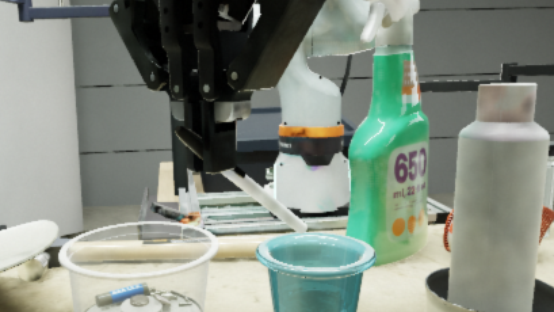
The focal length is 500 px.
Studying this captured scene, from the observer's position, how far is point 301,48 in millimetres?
896

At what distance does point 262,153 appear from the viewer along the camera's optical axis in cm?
123.2

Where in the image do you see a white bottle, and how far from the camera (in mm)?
(518, 156), 322 mm

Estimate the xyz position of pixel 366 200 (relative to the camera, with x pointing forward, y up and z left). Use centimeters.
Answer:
(48.3, -4.2, -8.3)

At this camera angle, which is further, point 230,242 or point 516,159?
point 230,242

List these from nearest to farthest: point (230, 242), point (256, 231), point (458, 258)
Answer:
1. point (458, 258)
2. point (230, 242)
3. point (256, 231)

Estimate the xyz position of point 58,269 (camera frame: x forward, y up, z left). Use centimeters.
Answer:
(47.0, -11.3, 21.7)

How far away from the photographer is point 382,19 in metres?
0.48

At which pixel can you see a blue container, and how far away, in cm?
(306, 286), 32.2 cm

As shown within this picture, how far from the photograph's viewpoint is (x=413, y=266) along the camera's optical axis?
492 millimetres

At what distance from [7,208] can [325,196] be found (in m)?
1.42

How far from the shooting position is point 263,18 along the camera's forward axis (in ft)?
0.73

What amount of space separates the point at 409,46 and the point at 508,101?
0.593ft

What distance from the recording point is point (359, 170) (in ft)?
1.58

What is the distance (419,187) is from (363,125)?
3.43 inches

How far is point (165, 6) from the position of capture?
0.819ft

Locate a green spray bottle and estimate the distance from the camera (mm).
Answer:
[392, 187], 486 mm

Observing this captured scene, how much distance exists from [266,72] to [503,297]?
221mm

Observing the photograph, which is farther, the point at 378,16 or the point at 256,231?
the point at 256,231

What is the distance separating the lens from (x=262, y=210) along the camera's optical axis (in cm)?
97.2
